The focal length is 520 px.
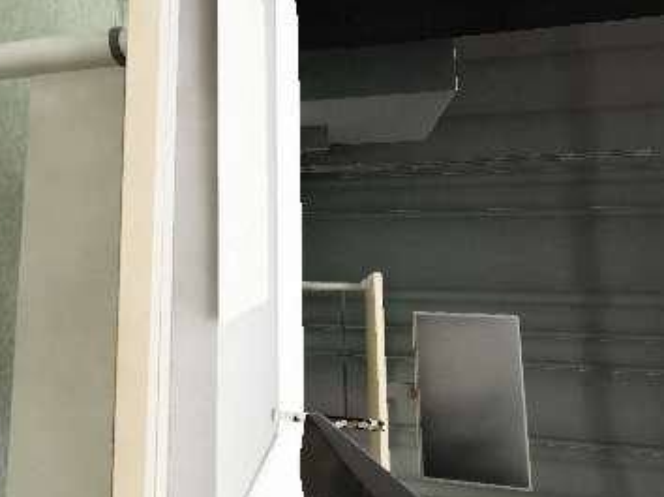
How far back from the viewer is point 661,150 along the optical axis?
1.46 meters

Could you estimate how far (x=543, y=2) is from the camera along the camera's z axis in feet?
5.06

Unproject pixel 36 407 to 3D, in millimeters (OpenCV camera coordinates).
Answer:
(-386, 209, 617)

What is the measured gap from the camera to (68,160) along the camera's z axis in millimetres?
635

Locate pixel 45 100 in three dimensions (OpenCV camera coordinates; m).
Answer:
(-0.403, -0.211, 0.640)

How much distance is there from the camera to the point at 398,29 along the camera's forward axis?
155.3 centimetres

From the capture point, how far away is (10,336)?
3.040 ft

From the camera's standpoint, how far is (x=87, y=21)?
124.1cm

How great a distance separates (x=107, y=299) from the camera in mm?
626

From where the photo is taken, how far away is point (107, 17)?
1.37m

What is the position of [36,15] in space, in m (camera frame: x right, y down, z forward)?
(-0.656, -0.526, 0.992)

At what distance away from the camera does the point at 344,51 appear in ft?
5.89
